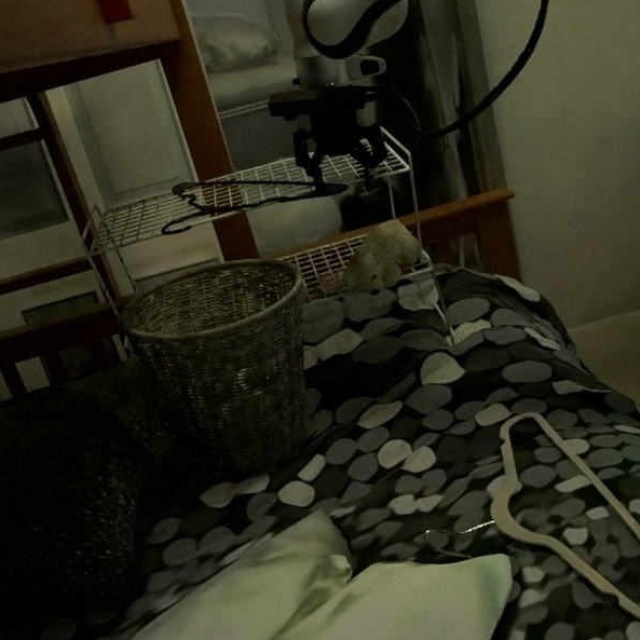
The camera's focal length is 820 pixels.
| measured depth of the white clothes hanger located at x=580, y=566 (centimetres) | 86 |
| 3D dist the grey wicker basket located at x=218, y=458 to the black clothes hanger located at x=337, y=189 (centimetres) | 46 |
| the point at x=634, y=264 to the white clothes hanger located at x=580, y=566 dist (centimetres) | 209 |
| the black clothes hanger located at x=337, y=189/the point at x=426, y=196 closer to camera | black clothes hanger located at x=337, y=189 |
